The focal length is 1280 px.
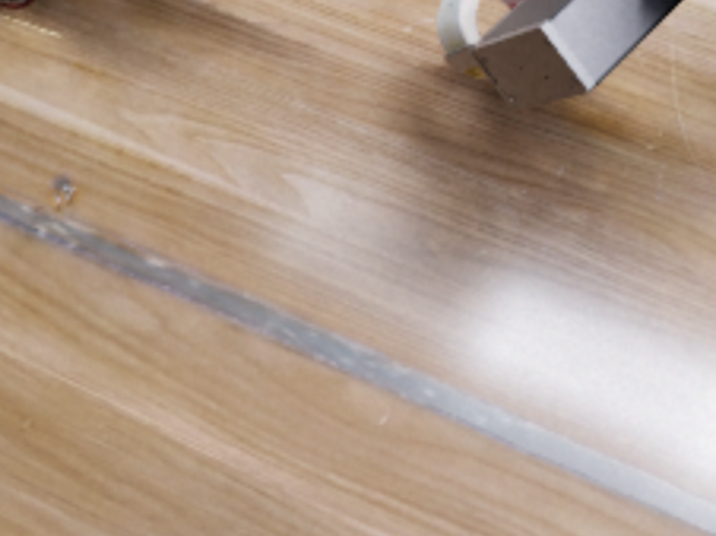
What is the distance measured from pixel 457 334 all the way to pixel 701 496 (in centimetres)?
18.7

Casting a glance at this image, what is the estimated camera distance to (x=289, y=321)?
88.2cm

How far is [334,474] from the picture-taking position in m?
0.849

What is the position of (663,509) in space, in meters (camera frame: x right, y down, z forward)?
(0.195, 0.154, 0.835)

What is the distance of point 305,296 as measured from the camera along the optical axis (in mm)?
887

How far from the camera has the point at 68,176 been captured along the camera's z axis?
0.921 metres

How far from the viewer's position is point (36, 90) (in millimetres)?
944

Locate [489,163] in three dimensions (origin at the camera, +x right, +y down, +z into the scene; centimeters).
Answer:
(9.3, -7.4, 91.3)

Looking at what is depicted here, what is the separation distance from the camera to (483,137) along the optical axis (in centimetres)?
92.0

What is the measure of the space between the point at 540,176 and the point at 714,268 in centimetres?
13.3

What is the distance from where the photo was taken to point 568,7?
0.643 m

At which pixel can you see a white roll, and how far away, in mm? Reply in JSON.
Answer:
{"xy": [454, 14], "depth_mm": 805}

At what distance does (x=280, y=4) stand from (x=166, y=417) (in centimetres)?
32.1

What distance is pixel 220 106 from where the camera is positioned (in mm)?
934

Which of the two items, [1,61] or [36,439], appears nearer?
[36,439]

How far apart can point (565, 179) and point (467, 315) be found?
12.2 cm
